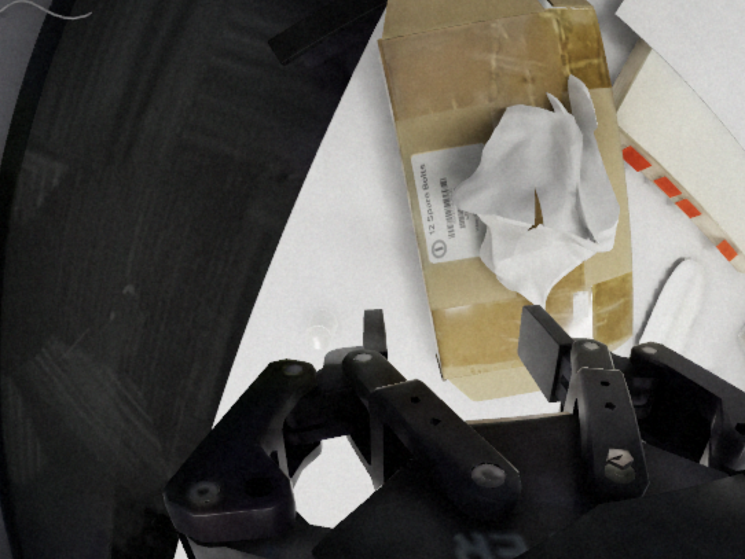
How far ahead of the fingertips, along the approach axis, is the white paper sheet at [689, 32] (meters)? 0.146 m
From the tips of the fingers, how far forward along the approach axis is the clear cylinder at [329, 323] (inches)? 6.5 in
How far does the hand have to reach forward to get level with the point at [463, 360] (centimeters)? 13.4 cm
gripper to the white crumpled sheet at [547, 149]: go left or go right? right
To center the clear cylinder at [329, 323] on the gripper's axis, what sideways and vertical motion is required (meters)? left 0.061 m / down 0.070 m
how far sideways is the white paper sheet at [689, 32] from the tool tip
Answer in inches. right 9.1 in
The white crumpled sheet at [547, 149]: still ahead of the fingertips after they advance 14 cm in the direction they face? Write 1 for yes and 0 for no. 0
